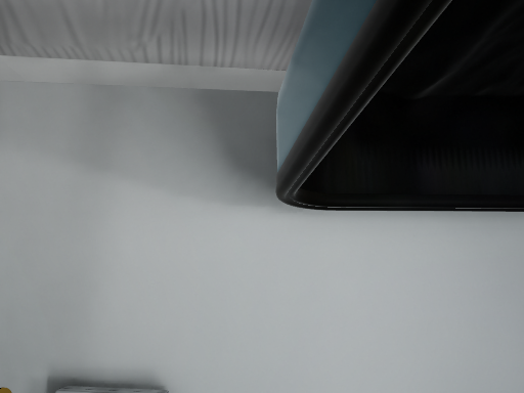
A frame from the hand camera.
Input: Is the spot at pixel (x=95, y=375) left or right of the gripper, and by how much?
Output: Left 12.1 cm.
Input: How far to the side of the end effector does the spot at pixel (x=482, y=295) lie?
Output: Right 17.7 cm.
Input: tool tip to the spot at pixel (x=451, y=103), distance please
Output: 38.4 cm.
